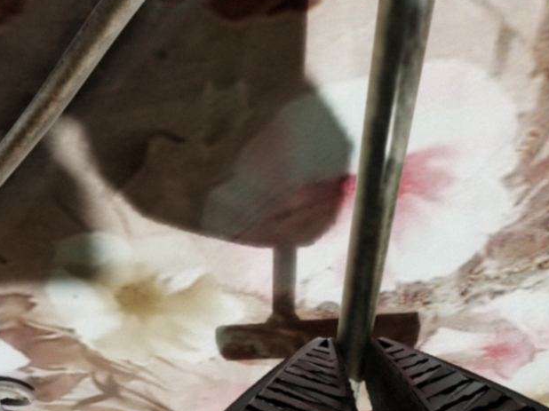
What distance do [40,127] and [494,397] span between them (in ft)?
0.379

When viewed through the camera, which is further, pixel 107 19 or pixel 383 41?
pixel 107 19

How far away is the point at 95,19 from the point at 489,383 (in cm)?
10.9

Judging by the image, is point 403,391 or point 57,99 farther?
point 57,99

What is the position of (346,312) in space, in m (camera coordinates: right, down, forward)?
(0.016, 0.024, 0.075)

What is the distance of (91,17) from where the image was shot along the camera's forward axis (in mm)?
74

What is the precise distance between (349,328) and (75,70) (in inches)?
3.41

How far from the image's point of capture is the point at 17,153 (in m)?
0.090

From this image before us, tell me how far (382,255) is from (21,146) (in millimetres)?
93

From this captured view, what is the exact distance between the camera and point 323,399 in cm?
5.9

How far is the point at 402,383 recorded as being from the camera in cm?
6.4

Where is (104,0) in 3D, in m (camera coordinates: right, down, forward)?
(-0.036, -0.043, 0.073)

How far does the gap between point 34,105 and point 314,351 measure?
89 millimetres

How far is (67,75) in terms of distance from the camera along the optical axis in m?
0.080

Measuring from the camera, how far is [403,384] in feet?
0.209

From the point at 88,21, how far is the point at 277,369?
0.085m

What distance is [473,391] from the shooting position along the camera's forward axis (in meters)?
0.061

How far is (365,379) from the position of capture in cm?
8.7

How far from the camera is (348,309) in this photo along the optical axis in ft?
0.244

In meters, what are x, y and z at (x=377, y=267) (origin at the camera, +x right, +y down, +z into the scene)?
(0.021, 0.013, 0.068)
